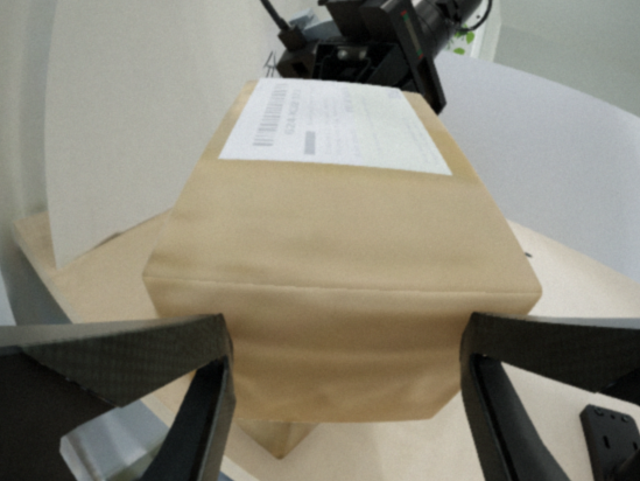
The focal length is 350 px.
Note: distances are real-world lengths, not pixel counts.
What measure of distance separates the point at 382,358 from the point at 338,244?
3.5 cm

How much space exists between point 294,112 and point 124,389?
12.0 centimetres

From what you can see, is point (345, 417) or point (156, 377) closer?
point (156, 377)

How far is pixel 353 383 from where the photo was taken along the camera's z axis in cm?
9.8

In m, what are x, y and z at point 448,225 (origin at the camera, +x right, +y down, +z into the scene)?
(0.033, -0.004, 0.085)

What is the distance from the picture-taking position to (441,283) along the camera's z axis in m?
0.070

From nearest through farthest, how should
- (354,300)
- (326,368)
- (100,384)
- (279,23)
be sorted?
(100,384) → (354,300) → (326,368) → (279,23)

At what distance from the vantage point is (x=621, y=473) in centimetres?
13.1

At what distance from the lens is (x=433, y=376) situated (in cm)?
9.7

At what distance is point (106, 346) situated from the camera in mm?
31

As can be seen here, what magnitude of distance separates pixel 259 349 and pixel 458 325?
5.0 cm

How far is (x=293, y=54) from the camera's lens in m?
0.249

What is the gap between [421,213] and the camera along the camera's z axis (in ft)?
0.289

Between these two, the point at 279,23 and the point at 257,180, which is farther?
the point at 279,23

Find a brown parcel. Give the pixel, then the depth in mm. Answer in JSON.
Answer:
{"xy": [389, 210], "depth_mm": 88}

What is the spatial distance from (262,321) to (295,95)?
0.365 feet

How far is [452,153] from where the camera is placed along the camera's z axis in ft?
0.386

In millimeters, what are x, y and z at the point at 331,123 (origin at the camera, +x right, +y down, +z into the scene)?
(4, -44, 126)
